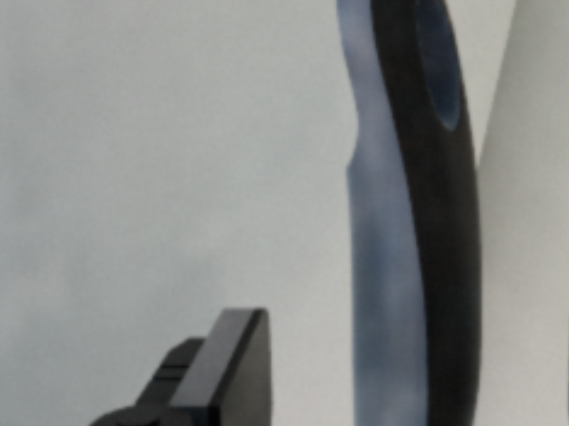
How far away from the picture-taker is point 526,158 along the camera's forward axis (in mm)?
487

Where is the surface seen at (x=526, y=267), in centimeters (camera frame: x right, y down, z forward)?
(14.1, 3.2, 52.9)

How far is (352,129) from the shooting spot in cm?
34.5

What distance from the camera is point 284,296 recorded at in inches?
14.26

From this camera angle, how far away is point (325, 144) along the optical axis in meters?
0.331

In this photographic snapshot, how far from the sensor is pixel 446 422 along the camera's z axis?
160 millimetres

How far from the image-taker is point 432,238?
142mm

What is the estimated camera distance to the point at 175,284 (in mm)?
287

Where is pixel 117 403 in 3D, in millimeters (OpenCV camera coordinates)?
(-49, 57, 291)

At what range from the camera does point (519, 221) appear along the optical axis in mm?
514

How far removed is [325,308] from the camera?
40.7 cm

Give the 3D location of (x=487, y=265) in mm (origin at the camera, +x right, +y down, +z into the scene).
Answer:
(122, 31, 547)
